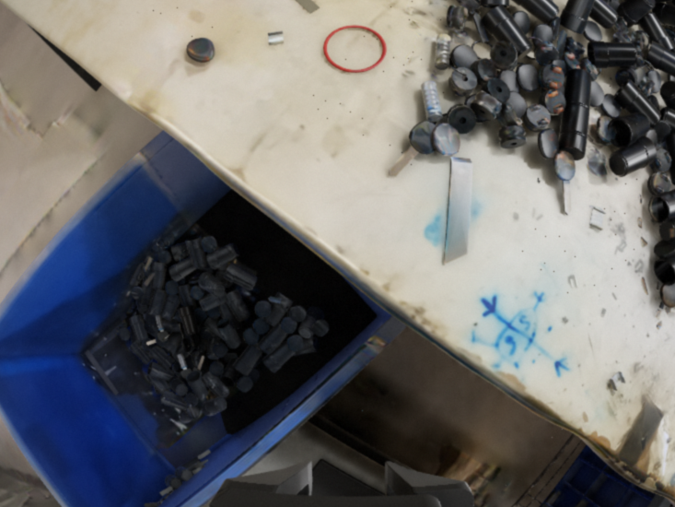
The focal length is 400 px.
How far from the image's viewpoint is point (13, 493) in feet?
2.728

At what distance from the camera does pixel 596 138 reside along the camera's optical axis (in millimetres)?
279

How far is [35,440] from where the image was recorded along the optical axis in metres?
0.438

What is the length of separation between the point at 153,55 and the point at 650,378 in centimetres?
49.7

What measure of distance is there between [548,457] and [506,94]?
1.107m

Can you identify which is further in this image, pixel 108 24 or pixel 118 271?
pixel 118 271

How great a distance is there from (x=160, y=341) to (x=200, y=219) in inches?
8.38

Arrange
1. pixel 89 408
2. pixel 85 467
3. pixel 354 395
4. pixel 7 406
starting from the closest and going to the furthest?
pixel 7 406 < pixel 85 467 < pixel 89 408 < pixel 354 395

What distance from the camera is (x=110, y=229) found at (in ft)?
1.661

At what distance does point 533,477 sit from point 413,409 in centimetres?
44.1

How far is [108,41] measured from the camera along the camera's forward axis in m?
0.287

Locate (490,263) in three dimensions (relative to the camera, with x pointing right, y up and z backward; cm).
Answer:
(10.6, -0.8, -26.7)

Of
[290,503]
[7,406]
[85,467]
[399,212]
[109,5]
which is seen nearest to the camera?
[290,503]

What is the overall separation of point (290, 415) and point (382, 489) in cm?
49.6

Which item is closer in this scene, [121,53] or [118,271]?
[121,53]

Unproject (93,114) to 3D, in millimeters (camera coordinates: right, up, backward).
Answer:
(-779, 422, -1066)

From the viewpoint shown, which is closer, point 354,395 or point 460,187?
point 460,187

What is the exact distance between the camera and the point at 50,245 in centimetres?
45.1

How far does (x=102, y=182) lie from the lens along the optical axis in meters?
1.041

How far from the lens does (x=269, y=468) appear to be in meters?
0.770

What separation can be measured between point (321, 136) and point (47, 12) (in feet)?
1.118

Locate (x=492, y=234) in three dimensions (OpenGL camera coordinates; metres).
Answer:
(0.109, 0.012, -0.269)

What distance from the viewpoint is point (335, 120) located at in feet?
0.913
